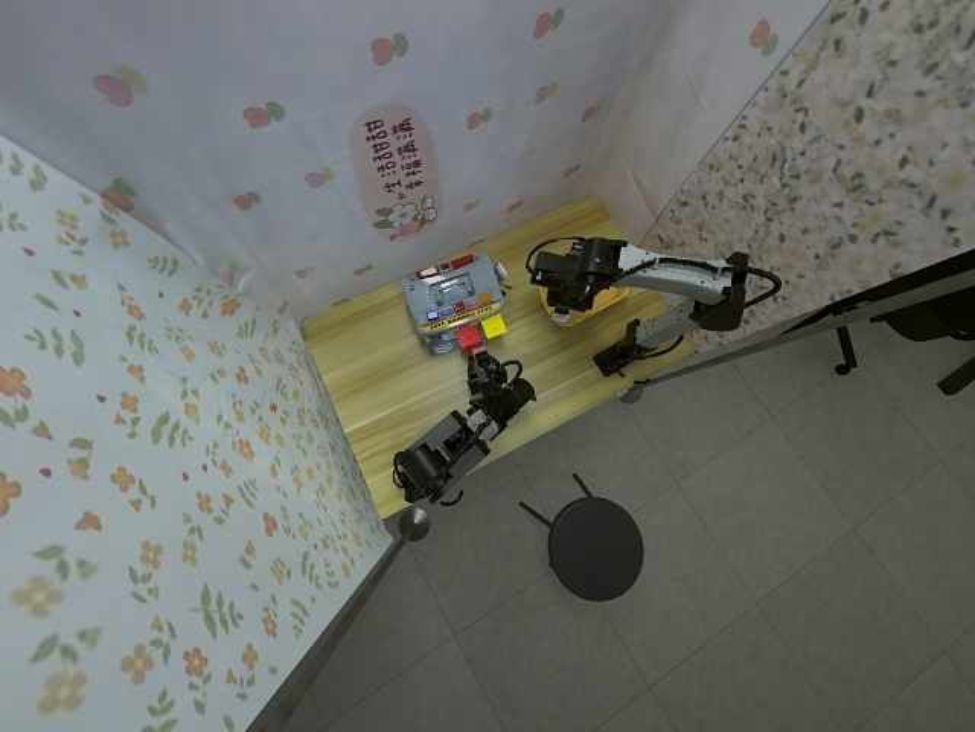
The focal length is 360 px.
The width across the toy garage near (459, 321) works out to 23.0 centimetres.
